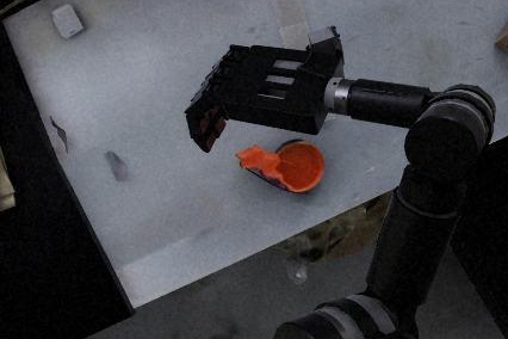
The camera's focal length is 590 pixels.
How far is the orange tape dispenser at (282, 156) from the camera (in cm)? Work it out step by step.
Actual span: about 8.5 cm
Edges: (269, 183), (291, 139)
Apparent span = sqrt((291 - 269)^2 + (183 - 139)^2) = 49 px
Distance from the camera = focal length * actual span / apparent span = 590 * 8.5 / 49 = 102.3 cm
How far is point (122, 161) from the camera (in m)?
1.11
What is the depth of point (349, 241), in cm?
142.6
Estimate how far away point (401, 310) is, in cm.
72.0
